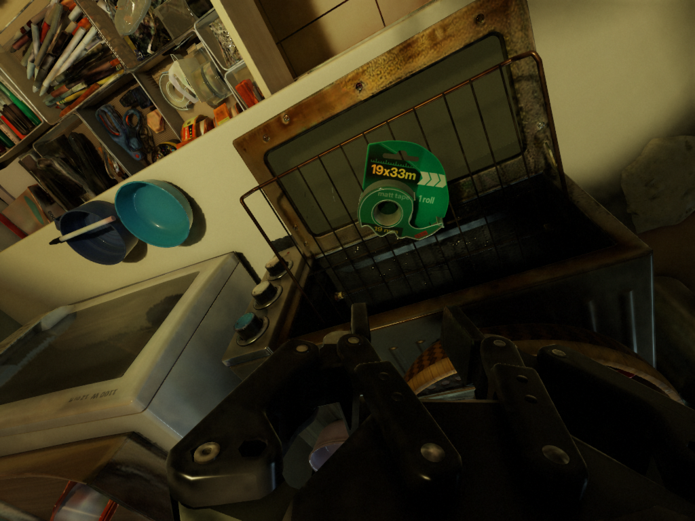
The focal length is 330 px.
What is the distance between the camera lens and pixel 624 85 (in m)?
0.40

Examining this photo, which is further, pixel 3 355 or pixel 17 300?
pixel 17 300

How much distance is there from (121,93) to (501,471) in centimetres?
84.3

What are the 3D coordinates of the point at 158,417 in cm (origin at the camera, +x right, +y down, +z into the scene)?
(-21.2, 17.6, 37.4)

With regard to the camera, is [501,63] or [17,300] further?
[17,300]

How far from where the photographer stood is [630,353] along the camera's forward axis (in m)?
0.25

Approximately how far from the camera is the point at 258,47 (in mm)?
524

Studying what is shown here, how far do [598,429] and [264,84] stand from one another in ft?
1.80

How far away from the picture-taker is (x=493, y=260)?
0.48 metres

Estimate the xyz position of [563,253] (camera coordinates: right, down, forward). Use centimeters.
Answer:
(28.4, -0.9, 43.9)

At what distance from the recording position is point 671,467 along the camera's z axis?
0.08 metres

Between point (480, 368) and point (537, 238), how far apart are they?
390 millimetres

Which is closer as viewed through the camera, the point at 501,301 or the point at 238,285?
the point at 501,301

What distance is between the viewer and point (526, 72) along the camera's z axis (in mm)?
345

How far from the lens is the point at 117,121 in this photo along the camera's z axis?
0.67 m

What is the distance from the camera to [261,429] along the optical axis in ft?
0.26

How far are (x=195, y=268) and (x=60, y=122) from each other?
42.0 cm
